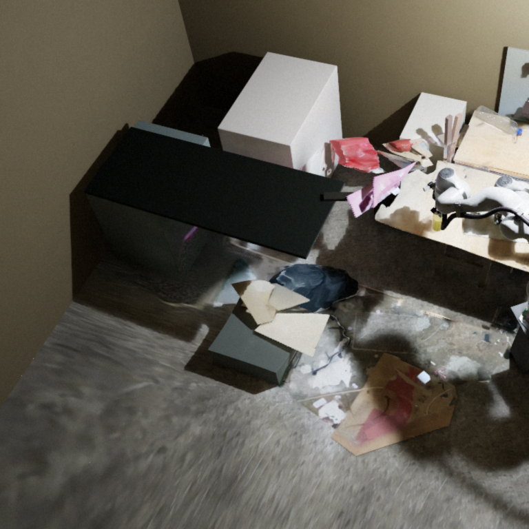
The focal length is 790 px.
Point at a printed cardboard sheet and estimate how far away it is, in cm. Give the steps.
Position in the image: (384, 418)
Edges: (358, 393), (425, 433)
Span in pixels = √((425 − 358)² + (433 − 393)²) = 78 px
Physical span ≈ 39.6 cm
Depth = focal length × physical span / span in pixels = 790 × 39.6 / 78 = 401.1 cm
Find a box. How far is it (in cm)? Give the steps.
Position in the image: (253, 338)
Edges: (253, 376), (284, 287)
Span in pixels = √((284 − 253)² + (376 − 287)²) = 94 px
Physical span ≈ 51.8 cm
Depth = focal length × physical span / span in pixels = 790 × 51.8 / 94 = 435.3 cm
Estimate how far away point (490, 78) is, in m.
4.300
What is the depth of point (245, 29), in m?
4.815
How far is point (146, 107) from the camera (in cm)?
488.0
